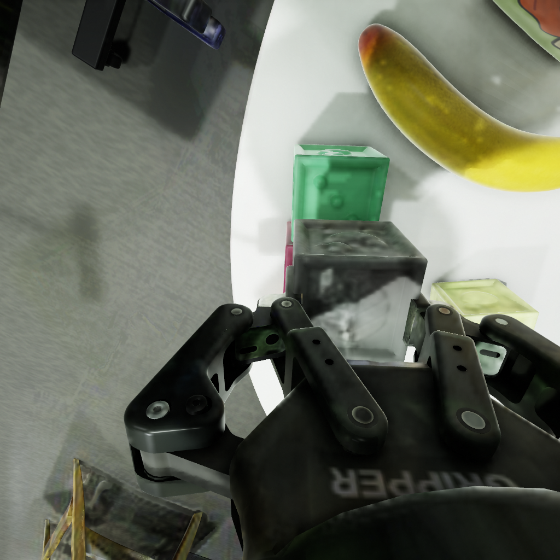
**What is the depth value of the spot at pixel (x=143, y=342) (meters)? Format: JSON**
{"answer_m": 1.26}

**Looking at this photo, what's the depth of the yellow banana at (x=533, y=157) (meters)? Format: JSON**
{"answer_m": 0.20}

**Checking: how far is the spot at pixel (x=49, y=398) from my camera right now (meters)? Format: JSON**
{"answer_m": 1.42}

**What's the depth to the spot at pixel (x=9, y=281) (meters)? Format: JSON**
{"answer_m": 1.16}

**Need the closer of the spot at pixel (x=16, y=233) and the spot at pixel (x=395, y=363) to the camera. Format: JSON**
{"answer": "spot at pixel (x=395, y=363)"}

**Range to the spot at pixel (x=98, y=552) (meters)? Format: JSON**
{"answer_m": 1.41}

